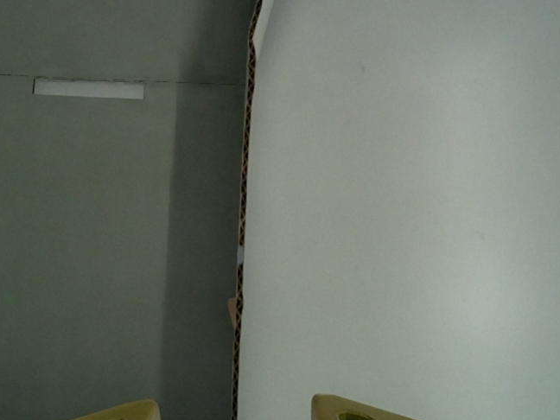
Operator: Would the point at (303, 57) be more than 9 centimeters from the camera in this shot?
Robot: Yep.
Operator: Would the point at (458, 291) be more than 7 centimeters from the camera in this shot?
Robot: Yep.
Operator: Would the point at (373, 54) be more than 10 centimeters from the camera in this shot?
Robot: Yep.
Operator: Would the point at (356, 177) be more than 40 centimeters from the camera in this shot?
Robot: Nope.
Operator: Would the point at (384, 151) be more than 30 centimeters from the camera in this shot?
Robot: Nope.
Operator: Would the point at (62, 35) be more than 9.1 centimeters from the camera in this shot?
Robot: Yep.
